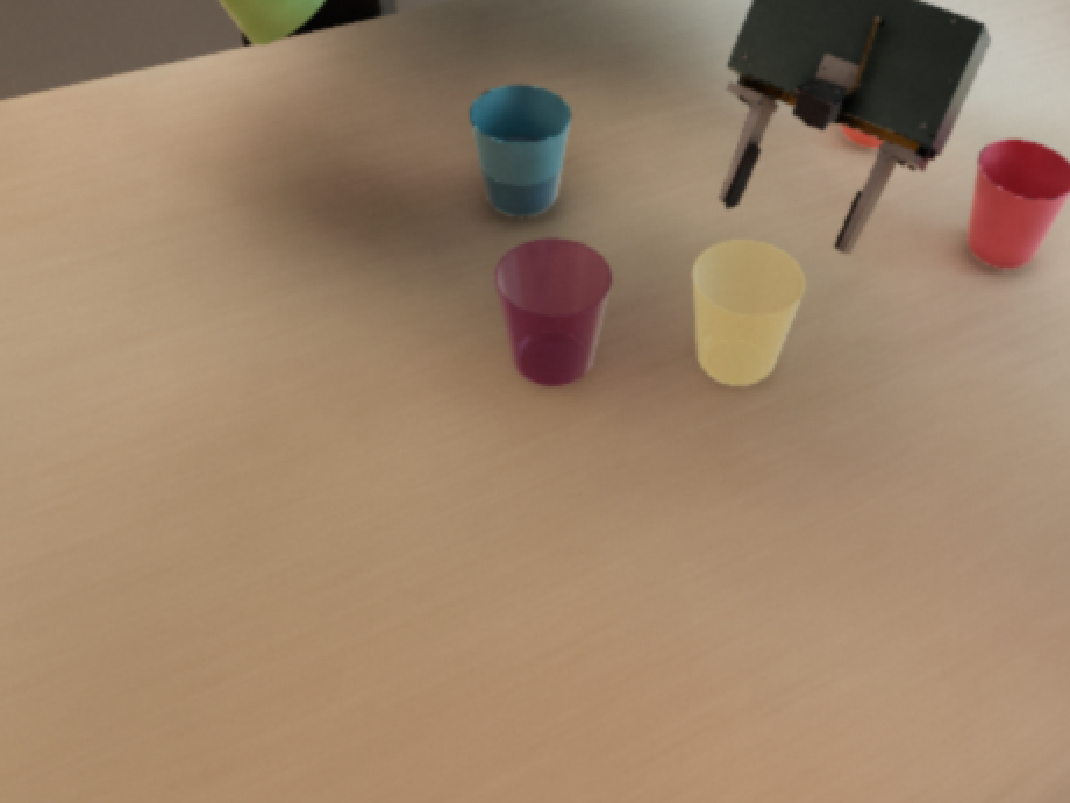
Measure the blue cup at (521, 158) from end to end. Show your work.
True span: about 10.2 cm
Opposite edges: (521, 86), (521, 216)
Span in pixels = 216 - 86 = 130 px
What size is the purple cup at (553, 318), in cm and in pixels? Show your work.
True span: about 10.2 cm
Opposite edges: (553, 237), (553, 385)
Span in pixels = 385 - 237 = 148 px
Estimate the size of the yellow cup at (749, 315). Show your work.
True span: about 10.2 cm
Opposite edges: (749, 240), (749, 385)
Span in pixels = 385 - 240 = 145 px
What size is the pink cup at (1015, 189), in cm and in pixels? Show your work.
True span: about 10.2 cm
Opposite edges: (976, 256), (1042, 144)
Span in pixels = sqrt((1042 - 976)^2 + (256 - 144)^2) = 130 px
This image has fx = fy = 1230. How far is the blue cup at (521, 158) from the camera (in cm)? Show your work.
Depth = focal length * true span / span in pixels = 1230 * 10.2 / 130 = 96.5 cm
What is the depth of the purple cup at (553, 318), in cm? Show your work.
Depth = focal length * true span / span in pixels = 1230 * 10.2 / 148 = 84.8 cm
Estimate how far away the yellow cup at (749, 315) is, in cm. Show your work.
Depth = focal length * true span / span in pixels = 1230 * 10.2 / 145 = 86.5 cm
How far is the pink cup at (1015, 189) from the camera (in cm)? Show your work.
Depth = focal length * true span / span in pixels = 1230 * 10.2 / 130 = 96.5 cm
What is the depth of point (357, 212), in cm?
96.6
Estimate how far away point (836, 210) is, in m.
1.025
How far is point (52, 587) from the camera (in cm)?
71.3
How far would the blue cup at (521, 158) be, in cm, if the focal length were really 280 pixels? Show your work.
Depth = focal length * true span / span in pixels = 280 * 10.2 / 130 = 22.0 cm
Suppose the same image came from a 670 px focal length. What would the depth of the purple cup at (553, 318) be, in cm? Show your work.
Depth = focal length * true span / span in pixels = 670 * 10.2 / 148 = 46.2 cm
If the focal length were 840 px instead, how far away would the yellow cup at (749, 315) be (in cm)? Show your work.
Depth = focal length * true span / span in pixels = 840 * 10.2 / 145 = 59.1 cm
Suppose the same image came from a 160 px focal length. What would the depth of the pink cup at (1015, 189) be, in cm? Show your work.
Depth = focal length * true span / span in pixels = 160 * 10.2 / 130 = 12.6 cm
